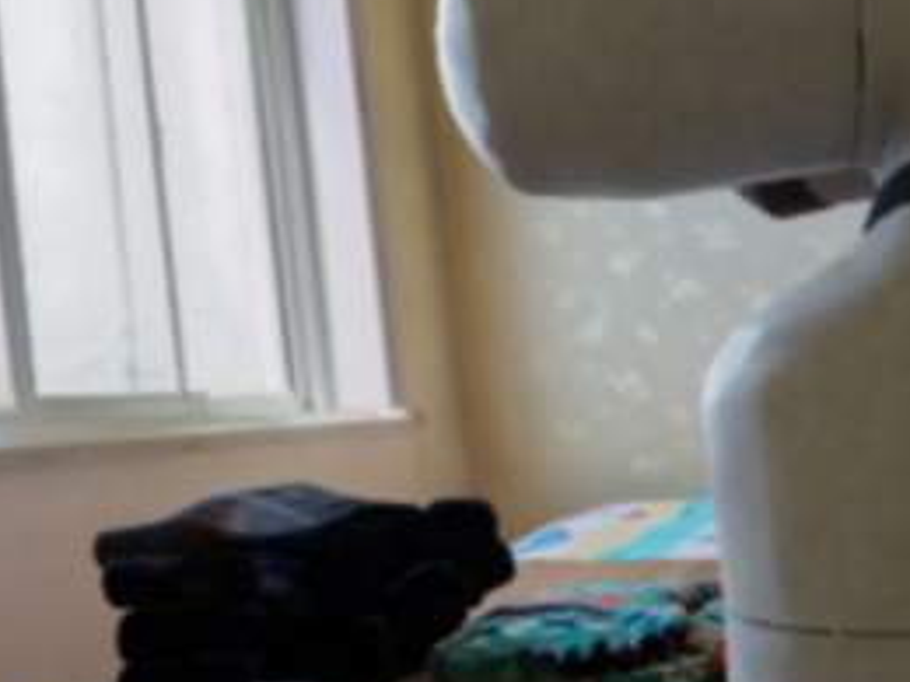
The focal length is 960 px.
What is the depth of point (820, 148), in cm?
29.5
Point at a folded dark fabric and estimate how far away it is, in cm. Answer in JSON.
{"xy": [253, 519], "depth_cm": 83.2}
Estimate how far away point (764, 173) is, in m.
0.308
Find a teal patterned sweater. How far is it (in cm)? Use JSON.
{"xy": [659, 662], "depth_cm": 68.1}
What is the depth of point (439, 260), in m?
2.301
